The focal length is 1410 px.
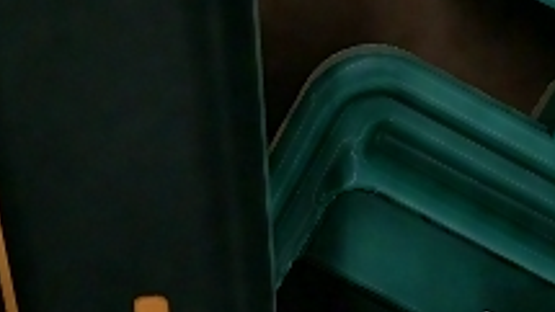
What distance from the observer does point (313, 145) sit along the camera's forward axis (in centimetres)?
20.9

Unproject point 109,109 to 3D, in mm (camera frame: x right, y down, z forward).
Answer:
(-16, -4, 131)

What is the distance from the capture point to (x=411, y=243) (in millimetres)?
224

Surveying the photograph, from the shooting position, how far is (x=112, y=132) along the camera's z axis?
0.434 feet

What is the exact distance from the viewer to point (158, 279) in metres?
0.141

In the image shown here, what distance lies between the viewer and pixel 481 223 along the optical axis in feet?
0.704

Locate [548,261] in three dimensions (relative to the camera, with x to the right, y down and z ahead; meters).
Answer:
(0.041, 0.016, 0.216)

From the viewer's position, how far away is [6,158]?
13.4 cm

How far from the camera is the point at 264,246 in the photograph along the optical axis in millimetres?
143

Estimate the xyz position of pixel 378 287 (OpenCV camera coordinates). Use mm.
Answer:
(16, 21, 226)

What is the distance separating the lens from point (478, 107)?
0.205 m

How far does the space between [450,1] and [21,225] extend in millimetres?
125

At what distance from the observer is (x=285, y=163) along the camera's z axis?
20.7 centimetres

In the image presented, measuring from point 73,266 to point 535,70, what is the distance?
0.129 meters
